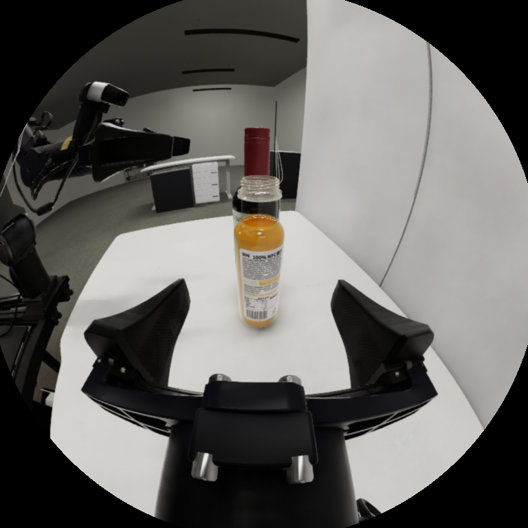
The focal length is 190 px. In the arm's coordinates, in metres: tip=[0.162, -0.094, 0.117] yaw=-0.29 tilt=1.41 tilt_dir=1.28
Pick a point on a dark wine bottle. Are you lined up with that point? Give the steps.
Dark wine bottle: at (251, 150)
Spot straight below the gripper: (259, 368)
Error right in the image: about -0.013 m
Error up in the image: about 0.132 m
Image right, in the arm's axes = (cos(yaw), sin(yaw)) = (cos(-0.29), sin(-0.29)) = (0.958, -0.286)
Image up, in the arm's axes = (-sin(yaw), cos(yaw)) = (0.286, 0.958)
Move = error right * image right + error up * image up = -0.013 * (0.958, -0.286) + 0.132 * (0.286, 0.958) = (0.025, 0.130) m
New position = tip + move = (0.162, -0.094) + (0.025, 0.130) = (0.187, 0.036) m
Length of the move = sqrt(0.025^2 + 0.130^2) = 0.132 m
Lined up (within 0.02 m)? 0.132 >= 0.02, so no
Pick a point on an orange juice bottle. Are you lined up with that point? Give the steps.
Orange juice bottle: at (259, 224)
Spot straight below the gripper: (259, 368)
Error right in the image: about -0.003 m
Error up in the image: about 0.069 m
Image right, in the arm's axes = (cos(yaw), sin(yaw)) = (cos(-0.29), sin(-0.29)) = (0.958, -0.286)
Image up, in the arm's axes = (-sin(yaw), cos(yaw)) = (0.286, 0.958)
Move = error right * image right + error up * image up = -0.003 * (0.958, -0.286) + 0.069 * (0.286, 0.958) = (0.017, 0.067) m
New position = tip + move = (0.162, -0.094) + (0.017, 0.067) = (0.179, -0.027) m
Length of the move = sqrt(0.017^2 + 0.067^2) = 0.069 m
Lined up (within 0.02 m)? 0.069 >= 0.02, so no
